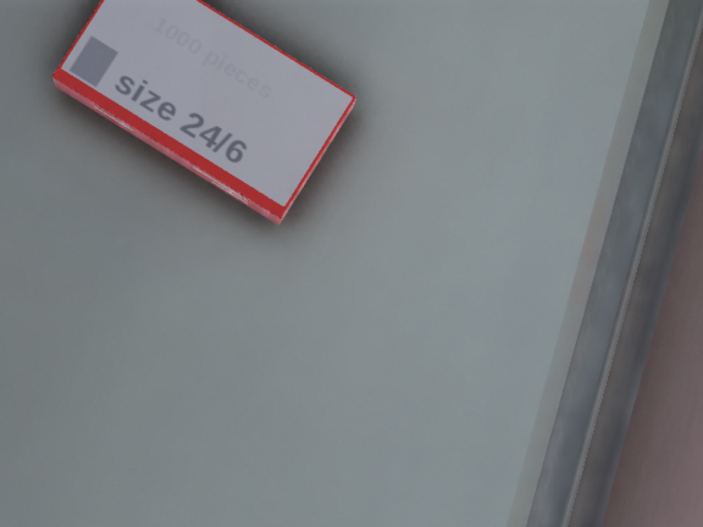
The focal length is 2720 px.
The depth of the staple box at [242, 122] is 69.9 cm.
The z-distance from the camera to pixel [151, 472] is 70.3 cm.
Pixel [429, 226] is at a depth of 71.4 cm.
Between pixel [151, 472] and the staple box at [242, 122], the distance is 9.3 cm.
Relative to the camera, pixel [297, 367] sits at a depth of 70.8 cm.
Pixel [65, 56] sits 69.9 cm from the camera.
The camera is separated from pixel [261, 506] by 70.3 cm.
